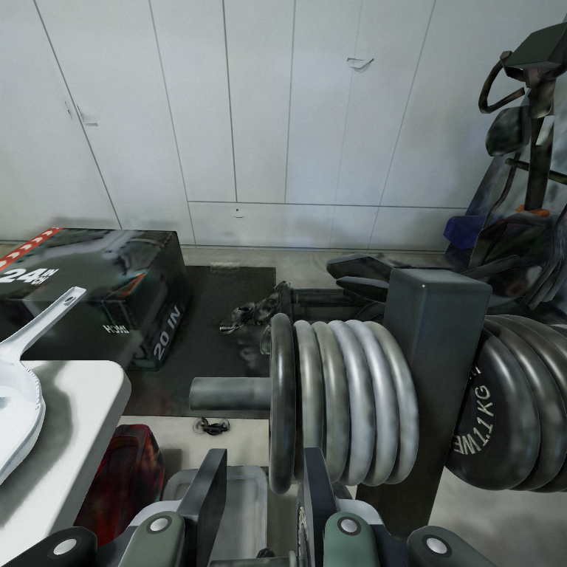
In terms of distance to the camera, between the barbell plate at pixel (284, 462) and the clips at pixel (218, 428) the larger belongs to the clips.
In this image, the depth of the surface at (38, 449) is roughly 31.3 cm.
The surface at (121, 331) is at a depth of 115.2 cm.
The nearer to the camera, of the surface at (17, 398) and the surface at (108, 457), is the surface at (17, 398).
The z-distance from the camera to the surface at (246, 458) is 106.6 cm.
